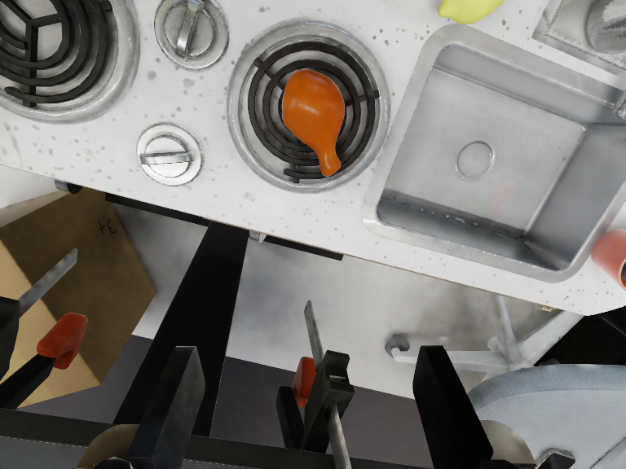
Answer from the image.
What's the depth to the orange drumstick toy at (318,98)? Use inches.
9.6
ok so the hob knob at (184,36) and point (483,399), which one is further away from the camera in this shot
point (483,399)
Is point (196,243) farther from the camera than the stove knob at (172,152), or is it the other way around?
point (196,243)
